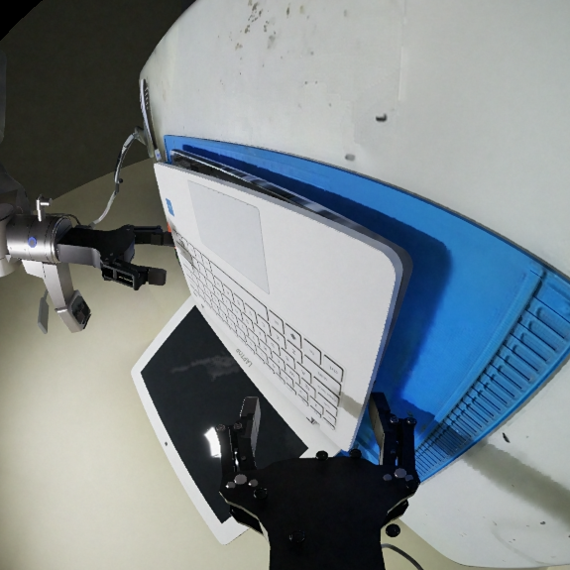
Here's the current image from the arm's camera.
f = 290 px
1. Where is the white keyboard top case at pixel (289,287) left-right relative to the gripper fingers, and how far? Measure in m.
0.014 m to the left
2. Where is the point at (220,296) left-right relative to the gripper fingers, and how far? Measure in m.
0.088 m to the left
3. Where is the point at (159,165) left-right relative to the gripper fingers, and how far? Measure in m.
0.155 m to the left
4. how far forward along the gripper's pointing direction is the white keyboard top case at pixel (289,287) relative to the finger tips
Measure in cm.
around 1.6 cm
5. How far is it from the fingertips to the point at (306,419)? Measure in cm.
around 9.9 cm
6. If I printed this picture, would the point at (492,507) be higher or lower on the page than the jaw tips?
lower
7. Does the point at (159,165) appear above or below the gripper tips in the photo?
above
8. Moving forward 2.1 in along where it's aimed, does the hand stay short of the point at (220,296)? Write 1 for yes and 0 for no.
1
